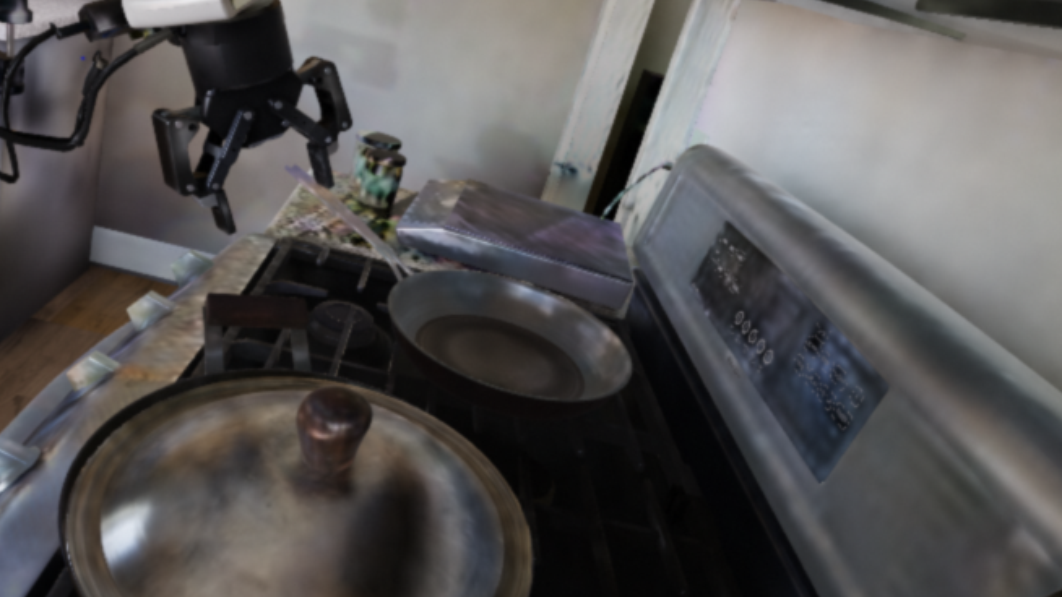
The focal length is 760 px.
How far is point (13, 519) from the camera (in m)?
0.491
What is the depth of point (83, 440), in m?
0.573
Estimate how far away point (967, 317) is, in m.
0.638
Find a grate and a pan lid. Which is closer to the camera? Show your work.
Grate: at (705, 531), depth: about 65.9 cm
Pan lid: at (362, 579), depth: about 38.0 cm
Depths: 38.0 < 65.9
Answer: pan lid
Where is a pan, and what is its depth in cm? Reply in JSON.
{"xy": [471, 335], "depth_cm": 86.0}
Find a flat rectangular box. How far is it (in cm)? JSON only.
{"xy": [442, 210], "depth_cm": 120.2}
